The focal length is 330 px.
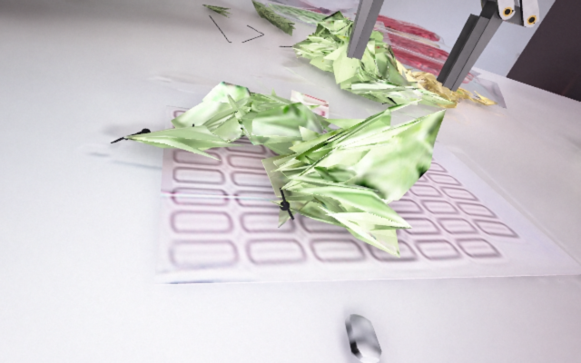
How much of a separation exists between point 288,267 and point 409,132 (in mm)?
73

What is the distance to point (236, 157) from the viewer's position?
15.9 centimetres

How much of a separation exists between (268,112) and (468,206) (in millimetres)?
122

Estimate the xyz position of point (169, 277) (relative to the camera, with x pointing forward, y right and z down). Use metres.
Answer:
(0.095, -0.035, 0.028)

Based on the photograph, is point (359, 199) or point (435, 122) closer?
point (359, 199)

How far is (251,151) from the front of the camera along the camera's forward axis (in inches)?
6.61

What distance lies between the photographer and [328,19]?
395mm

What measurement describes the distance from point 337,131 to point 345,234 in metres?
0.042

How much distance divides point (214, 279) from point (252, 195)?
0.151 feet

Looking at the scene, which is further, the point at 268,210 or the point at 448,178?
the point at 448,178

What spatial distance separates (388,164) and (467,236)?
2.42 inches

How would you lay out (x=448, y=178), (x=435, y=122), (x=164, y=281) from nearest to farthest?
1. (x=164, y=281)
2. (x=435, y=122)
3. (x=448, y=178)

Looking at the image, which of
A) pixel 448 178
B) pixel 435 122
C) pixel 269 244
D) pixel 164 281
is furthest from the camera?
pixel 448 178

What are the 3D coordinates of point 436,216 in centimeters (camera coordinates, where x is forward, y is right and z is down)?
(16.4, 7.3, 1.8)

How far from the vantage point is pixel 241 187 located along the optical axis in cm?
14.0

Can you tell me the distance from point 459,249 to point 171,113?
159 mm

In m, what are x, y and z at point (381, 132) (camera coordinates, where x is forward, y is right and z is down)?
(0.127, 0.036, -0.019)

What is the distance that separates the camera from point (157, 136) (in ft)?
0.428

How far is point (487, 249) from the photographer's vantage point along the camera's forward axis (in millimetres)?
152

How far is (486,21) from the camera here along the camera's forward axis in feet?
0.811

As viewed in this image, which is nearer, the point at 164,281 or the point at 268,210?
the point at 164,281

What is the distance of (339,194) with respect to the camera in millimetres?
115

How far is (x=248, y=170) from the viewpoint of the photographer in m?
0.152
